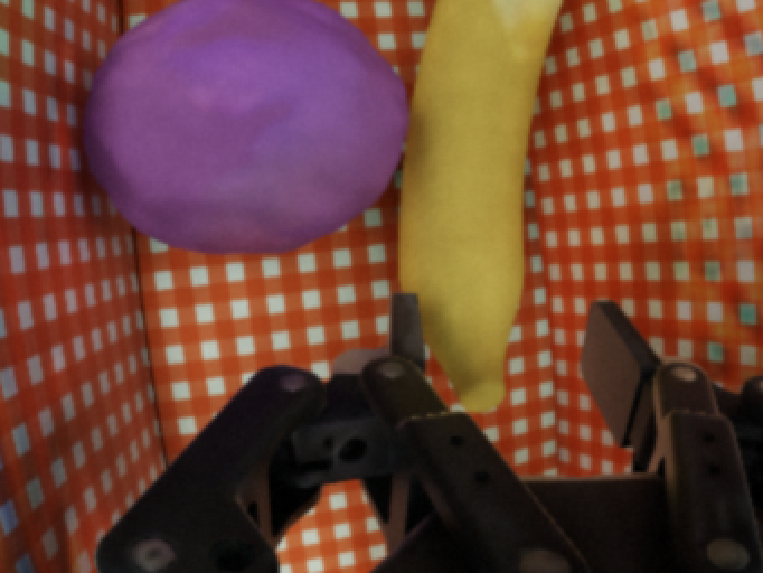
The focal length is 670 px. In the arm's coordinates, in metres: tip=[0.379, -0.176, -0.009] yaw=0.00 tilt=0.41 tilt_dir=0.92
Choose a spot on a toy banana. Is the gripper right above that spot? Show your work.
Toy banana: pixel (448, 148)
Going straight down, the gripper lands at: (467, 316)
Error right in the image ≈ -0.015 m
Error up in the image ≈ 0.047 m
Image right, in the arm's axes = (cos(yaw), sin(yaw)) = (cos(0.00), sin(0.00)) = (1.000, 0.000)
Image up, in the arm's axes = (-sin(yaw), cos(yaw)) = (0.000, 1.000)
Move = error right × image right + error up × image up = -0.015 × (1.000, 0.000) + 0.047 × (0.000, 1.000) = (-0.015, 0.047) m
Target = tip + move = (0.379, -0.176) + (-0.015, 0.047) = (0.364, -0.129) m
Length of the move = √((-0.015)² + 0.047²) = 0.049 m
Lined up (within 0.02 m)? 0.049 ≥ 0.02, so no
